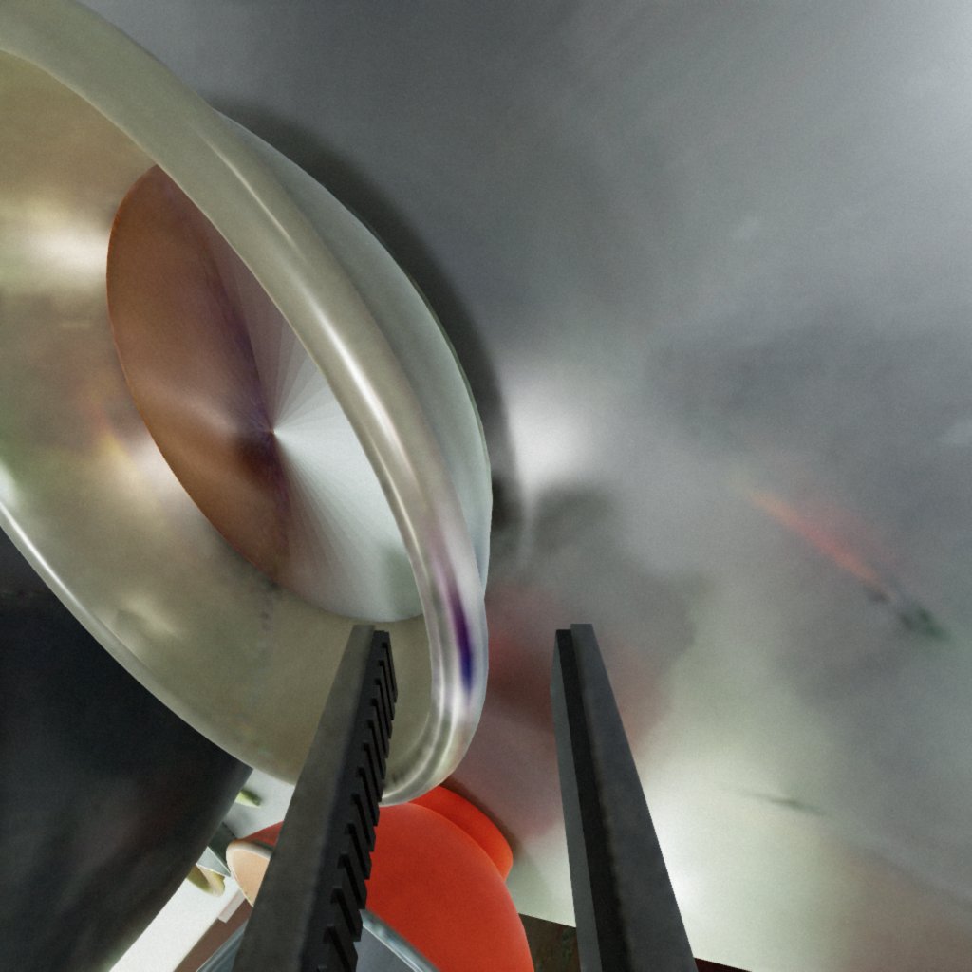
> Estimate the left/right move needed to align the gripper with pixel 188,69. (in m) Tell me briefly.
Close to 0.093 m to the left.
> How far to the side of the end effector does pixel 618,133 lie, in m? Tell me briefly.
0.033 m to the right, approximately.
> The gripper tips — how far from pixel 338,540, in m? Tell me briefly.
About 0.109 m.
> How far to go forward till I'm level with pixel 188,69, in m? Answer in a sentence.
Pixel 188,69 is 0.146 m ahead.
